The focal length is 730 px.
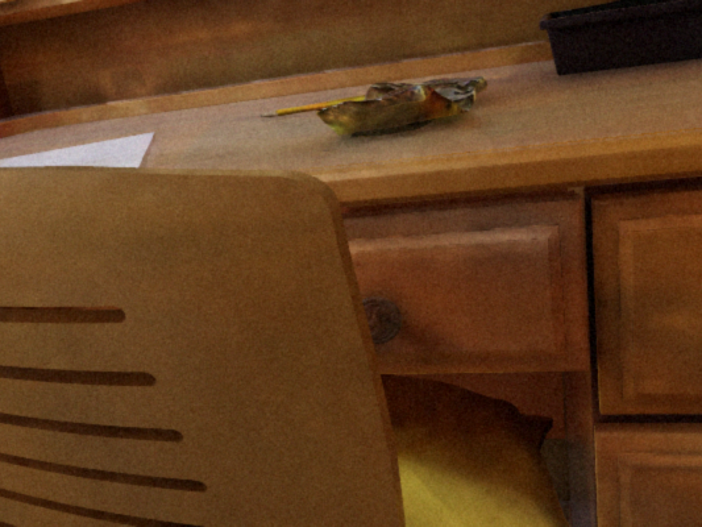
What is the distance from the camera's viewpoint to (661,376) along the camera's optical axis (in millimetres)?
448

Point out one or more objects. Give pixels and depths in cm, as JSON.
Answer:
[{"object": "shiny foil wrapper", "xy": [379, 113], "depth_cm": 51.1}]

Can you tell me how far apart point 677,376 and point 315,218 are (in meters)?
0.288

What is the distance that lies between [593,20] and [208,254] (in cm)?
49.2

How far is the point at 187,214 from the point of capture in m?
0.273

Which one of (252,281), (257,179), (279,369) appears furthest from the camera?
(279,369)

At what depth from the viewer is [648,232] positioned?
16.52 inches

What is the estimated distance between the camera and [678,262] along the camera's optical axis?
422mm

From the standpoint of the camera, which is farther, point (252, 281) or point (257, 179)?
point (252, 281)

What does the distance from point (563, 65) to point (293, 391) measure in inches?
18.84

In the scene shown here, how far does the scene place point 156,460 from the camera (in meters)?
0.366

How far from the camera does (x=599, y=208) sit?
42.8 cm

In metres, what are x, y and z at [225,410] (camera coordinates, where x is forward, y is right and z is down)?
(0.330, -0.057, 0.067)

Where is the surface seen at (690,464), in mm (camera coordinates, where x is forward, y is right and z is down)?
(465, 214, 126)

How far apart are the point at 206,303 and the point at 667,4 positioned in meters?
0.516

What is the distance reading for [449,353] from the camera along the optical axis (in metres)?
0.468

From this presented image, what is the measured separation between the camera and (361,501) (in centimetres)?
35.2

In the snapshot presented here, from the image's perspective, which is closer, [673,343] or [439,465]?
[673,343]
